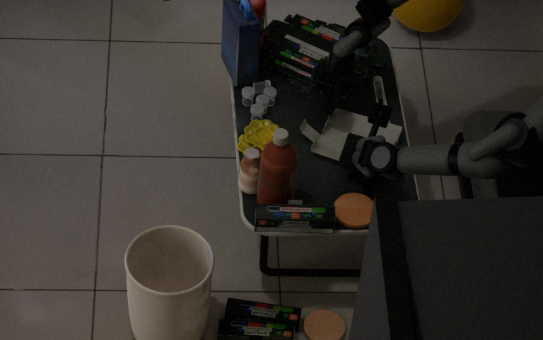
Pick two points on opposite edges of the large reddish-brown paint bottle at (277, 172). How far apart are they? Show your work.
Real span ≈ 7.4 cm
Edges: (259, 170), (296, 174)
Span in the image = √((296 − 259)² + (174 − 170)²) = 37 px
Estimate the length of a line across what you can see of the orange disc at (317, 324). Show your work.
Real span ≈ 8.9 cm
Edges: (303, 324), (344, 324)
Span in the image = 344 − 303 = 41 px
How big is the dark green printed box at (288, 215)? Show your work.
Real span ≈ 16.3 cm
Edges: (254, 215), (335, 217)
Span in the image = √((335 − 254)² + (217 − 215)²) = 81 px
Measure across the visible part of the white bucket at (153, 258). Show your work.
Real span ≈ 17.0 cm
Edges: (126, 282), (211, 282)
Span in the image = 211 − 126 = 85 px
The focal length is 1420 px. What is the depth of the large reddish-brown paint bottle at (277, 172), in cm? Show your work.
Distance from the camera = focal length × real span / span in the image = 1420 × 7.4 / 37 = 284.0 cm
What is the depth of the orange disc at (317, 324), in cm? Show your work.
Distance from the camera = focal length × real span / span in the image = 1420 × 8.9 / 41 = 308.2 cm
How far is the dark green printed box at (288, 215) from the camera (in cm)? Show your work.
Distance from the camera = focal length × real span / span in the image = 1420 × 16.3 / 81 = 285.8 cm
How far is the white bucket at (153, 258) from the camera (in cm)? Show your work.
Distance from the camera = focal length × real span / span in the image = 1420 × 17.0 / 85 = 284.0 cm
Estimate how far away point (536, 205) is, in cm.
254.0
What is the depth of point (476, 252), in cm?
245.6
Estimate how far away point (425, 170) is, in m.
2.708
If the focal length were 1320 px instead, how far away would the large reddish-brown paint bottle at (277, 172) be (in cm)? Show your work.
Distance from the camera = focal length × real span / span in the image = 1320 × 7.4 / 37 = 264.0 cm
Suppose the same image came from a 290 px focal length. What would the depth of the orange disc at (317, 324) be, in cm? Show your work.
Distance from the camera = focal length × real span / span in the image = 290 × 8.9 / 41 = 63.0 cm
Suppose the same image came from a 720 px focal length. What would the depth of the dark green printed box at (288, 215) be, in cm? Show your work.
Distance from the camera = focal length × real span / span in the image = 720 × 16.3 / 81 = 144.9 cm
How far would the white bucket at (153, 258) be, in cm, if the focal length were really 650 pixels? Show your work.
Distance from the camera = focal length × real span / span in the image = 650 × 17.0 / 85 = 130.0 cm
